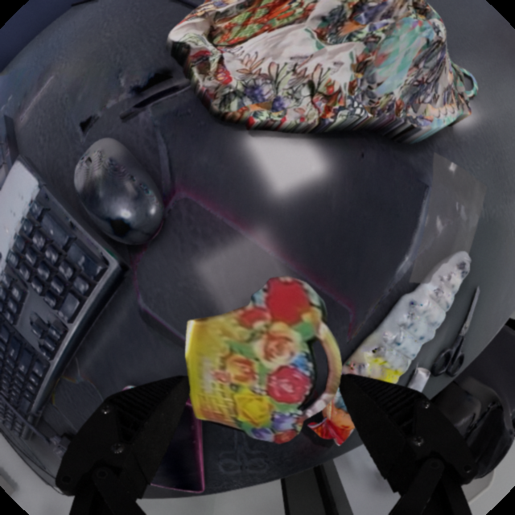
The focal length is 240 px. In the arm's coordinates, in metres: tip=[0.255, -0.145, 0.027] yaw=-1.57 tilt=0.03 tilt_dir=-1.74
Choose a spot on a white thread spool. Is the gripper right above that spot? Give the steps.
White thread spool: at (416, 381)
Where the gripper would land: (261, 342)
Error right in the image ≈ 0.160 m
Error up in the image ≈ -0.057 m
Image right, in the arm's axes = (cos(yaw), sin(yaw)) = (cos(-1.57), sin(-1.57)) = (0.001, -1.000)
Image up, in the arm's axes = (-sin(yaw), cos(yaw)) = (1.000, 0.001)
Move = error right × image right + error up × image up = 0.160 × (0.001, -1.000) + (-0.057) × (1.000, 0.001) = (-0.057, -0.160) m
New position = tip + move = (0.255, -0.145) + (-0.057, -0.160) = (0.198, -0.305) m
Distance to move = √((-0.057)² + (-0.160)²) = 0.170 m
Lined up (within 0.02 m)? 0.170 ≥ 0.02, so no
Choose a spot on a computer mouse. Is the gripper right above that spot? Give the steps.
Computer mouse: at (112, 183)
Where the gripper would land: (261, 342)
Error right in the image ≈ -0.109 m
Error up in the image ≈ 0.126 m
Image right, in the arm's axes = (cos(yaw), sin(yaw)) = (cos(-1.57), sin(-1.57)) = (0.001, -1.000)
Image up, in the arm's axes = (-sin(yaw), cos(yaw)) = (1.000, 0.001)
Move = error right × image right + error up × image up = -0.109 × (0.001, -1.000) + 0.126 × (1.000, 0.001) = (0.126, 0.109) m
New position = tip + move = (0.255, -0.145) + (0.126, 0.109) = (0.381, -0.036) m
Distance to move = √(0.126² + 0.109²) = 0.167 m
Lined up (within 0.02 m)? 0.167 ≥ 0.02, so no
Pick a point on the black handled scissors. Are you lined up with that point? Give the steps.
Black handled scissors: at (451, 352)
Where the gripper would land: (261, 342)
Error right in the image ≈ 0.215 m
Error up in the image ≈ -0.036 m
Image right, in the arm's axes = (cos(yaw), sin(yaw)) = (cos(-1.57), sin(-1.57)) = (0.001, -1.000)
Image up, in the arm's axes = (-sin(yaw), cos(yaw)) = (1.000, 0.001)
Move = error right × image right + error up × image up = 0.215 × (0.001, -1.000) + (-0.036) × (1.000, 0.001) = (-0.036, -0.215) m
New position = tip + move = (0.255, -0.145) + (-0.036, -0.215) = (0.219, -0.360) m
Distance to move = √((-0.036)² + (-0.215)²) = 0.218 m
Lined up (within 0.02 m)? 0.218 ≥ 0.02, so no
